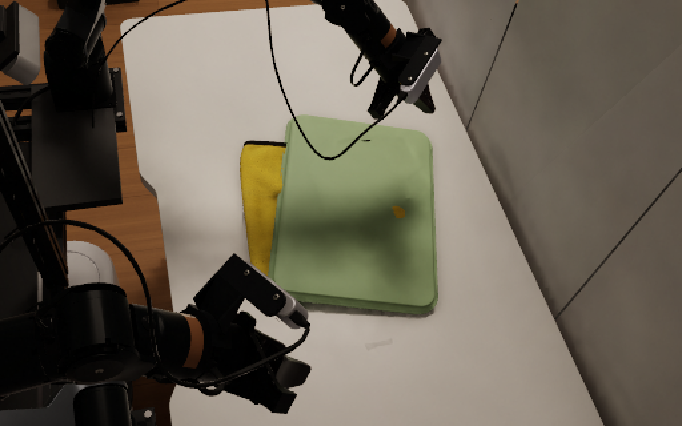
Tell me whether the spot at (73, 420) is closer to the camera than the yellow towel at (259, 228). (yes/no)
Yes.
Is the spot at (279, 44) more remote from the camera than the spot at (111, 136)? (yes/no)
Yes.
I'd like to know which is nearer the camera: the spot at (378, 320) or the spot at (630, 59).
The spot at (630, 59).
